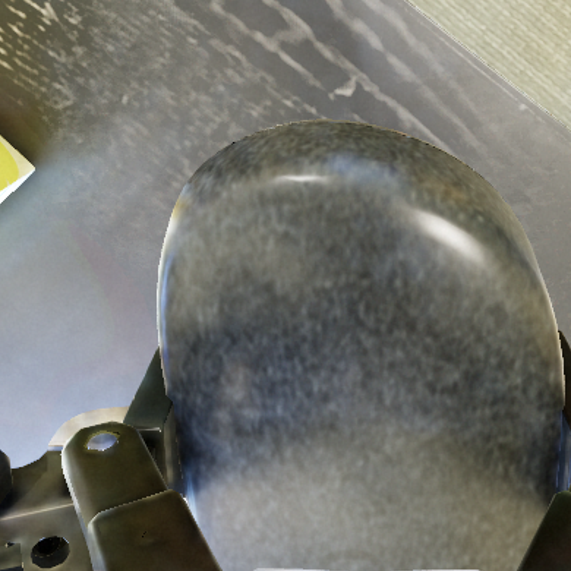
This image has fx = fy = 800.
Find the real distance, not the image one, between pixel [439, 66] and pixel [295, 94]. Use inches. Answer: My estimate is 2.3 in.
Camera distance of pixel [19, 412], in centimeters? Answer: It's about 38.2 cm away.
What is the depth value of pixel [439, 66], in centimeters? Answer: It's roughly 30.1 cm from the lens.
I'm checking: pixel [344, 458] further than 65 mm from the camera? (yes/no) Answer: yes
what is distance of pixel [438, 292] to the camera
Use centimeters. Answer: Somewhere near 12.6 cm.
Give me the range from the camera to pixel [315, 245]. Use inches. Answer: 5.0 in.
